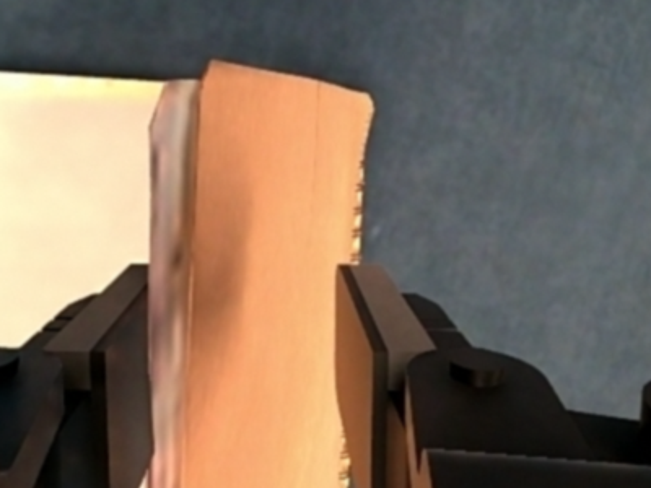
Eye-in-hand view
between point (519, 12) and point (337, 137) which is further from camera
point (519, 12)

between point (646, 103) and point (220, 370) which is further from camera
point (646, 103)

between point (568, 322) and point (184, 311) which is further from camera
point (568, 322)

